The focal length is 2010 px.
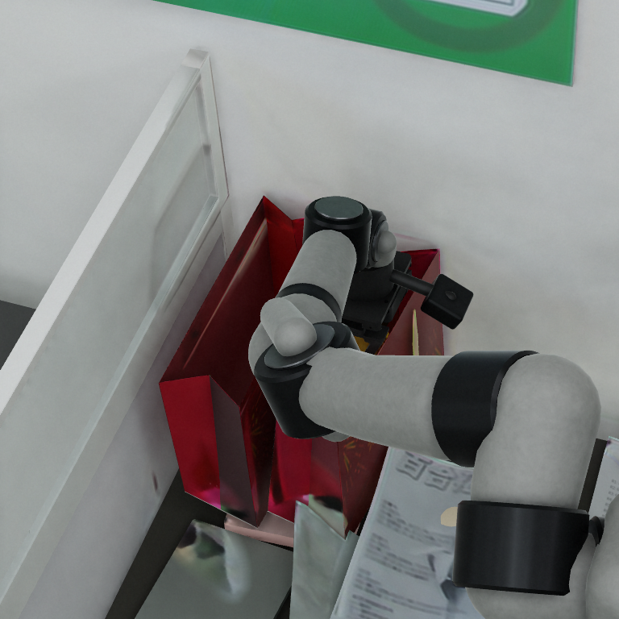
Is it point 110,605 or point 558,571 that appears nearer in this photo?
point 558,571

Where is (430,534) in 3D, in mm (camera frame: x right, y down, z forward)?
(128, 238, 2129)

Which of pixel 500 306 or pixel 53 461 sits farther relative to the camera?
pixel 500 306

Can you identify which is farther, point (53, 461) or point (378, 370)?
point (53, 461)

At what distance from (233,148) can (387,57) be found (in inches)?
9.83

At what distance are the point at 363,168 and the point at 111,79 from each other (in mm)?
290

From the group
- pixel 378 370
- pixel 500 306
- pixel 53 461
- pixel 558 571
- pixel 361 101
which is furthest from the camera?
pixel 500 306

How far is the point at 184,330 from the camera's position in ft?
7.146

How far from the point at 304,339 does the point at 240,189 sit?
0.613 m

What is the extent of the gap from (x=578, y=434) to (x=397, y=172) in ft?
2.407

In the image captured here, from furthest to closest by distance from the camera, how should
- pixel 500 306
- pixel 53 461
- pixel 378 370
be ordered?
pixel 500 306, pixel 53 461, pixel 378 370

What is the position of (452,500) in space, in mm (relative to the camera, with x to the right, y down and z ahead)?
(153, 205, 2156)

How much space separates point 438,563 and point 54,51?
0.686 meters

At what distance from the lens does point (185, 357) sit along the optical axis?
207.8cm

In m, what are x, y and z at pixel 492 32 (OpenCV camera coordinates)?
(0.176, -0.265, 1.929)

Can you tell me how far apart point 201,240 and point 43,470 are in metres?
0.372

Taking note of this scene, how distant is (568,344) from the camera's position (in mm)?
2225

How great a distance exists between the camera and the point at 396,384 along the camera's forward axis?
1.528m

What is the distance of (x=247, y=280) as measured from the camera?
2.206 m

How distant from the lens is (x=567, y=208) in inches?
81.67

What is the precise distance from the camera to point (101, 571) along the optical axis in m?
2.083

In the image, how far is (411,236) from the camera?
2.188 m

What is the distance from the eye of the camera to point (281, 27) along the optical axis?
203.2 centimetres
